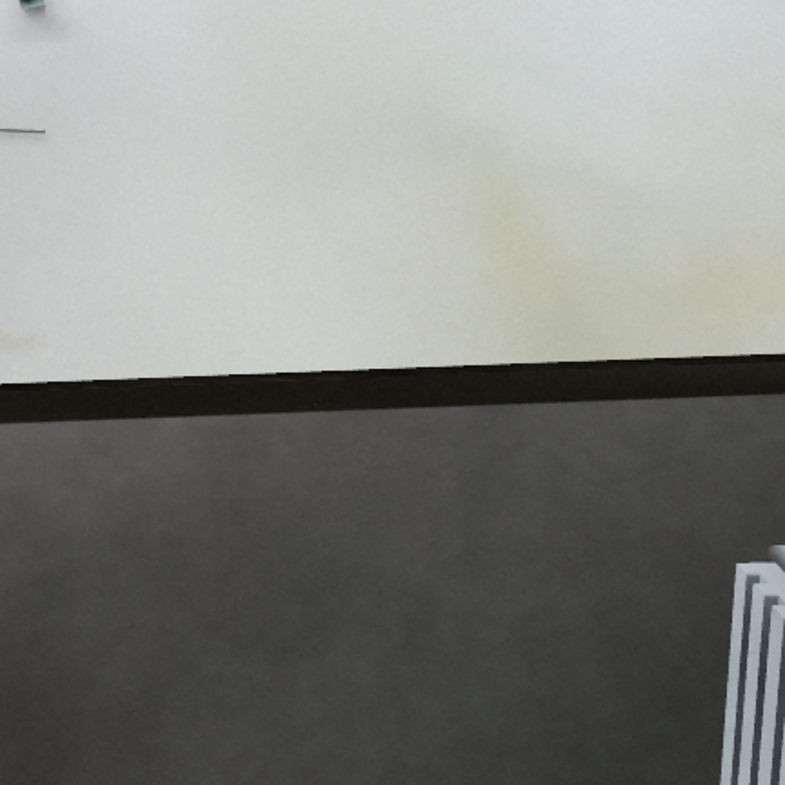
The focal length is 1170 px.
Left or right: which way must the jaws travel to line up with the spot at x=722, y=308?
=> right
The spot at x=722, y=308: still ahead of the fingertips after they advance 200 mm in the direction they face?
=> yes
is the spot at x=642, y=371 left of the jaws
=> no
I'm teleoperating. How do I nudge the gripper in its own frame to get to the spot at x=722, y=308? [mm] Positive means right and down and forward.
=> 152, 26, 363
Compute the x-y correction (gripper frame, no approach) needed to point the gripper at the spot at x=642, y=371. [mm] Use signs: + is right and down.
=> 118, 48
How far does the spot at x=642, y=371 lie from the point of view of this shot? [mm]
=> 456
